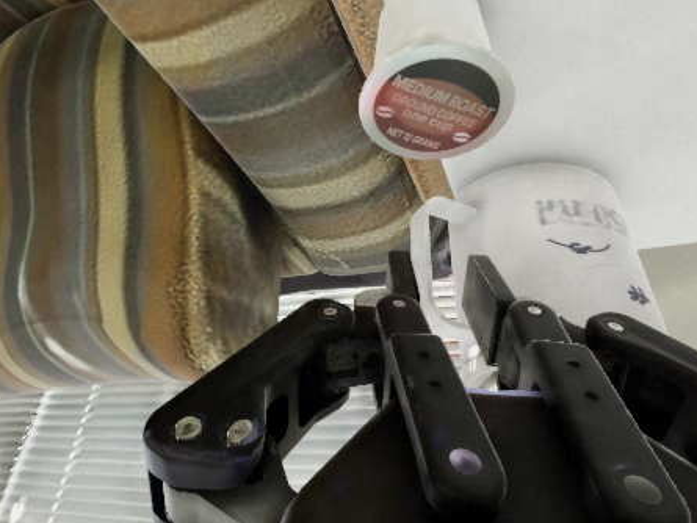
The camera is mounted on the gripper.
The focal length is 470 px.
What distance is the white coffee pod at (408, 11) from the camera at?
5.8 inches

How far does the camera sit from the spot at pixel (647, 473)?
2.9 inches

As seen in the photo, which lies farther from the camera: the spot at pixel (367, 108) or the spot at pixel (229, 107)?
The spot at pixel (229, 107)

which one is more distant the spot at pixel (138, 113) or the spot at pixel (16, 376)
The spot at pixel (16, 376)

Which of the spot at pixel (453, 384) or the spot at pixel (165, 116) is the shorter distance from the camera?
The spot at pixel (453, 384)

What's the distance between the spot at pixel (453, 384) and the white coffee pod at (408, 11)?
4.7 inches

